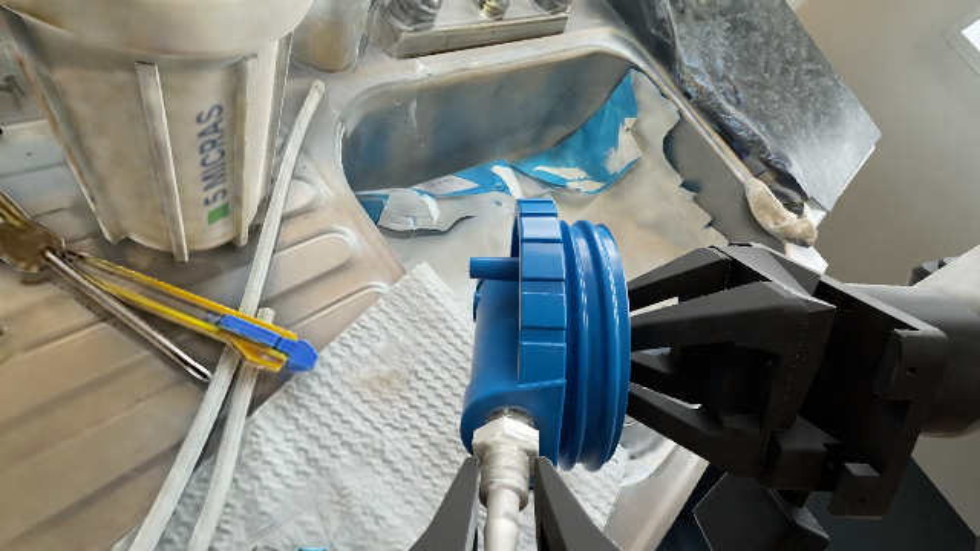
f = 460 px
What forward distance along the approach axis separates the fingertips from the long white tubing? 2.5 inches
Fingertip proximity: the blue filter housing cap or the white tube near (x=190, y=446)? the blue filter housing cap
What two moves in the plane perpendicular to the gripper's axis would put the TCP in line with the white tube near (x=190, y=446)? 5.7 inches to the left, 2.4 inches down
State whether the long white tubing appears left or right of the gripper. left
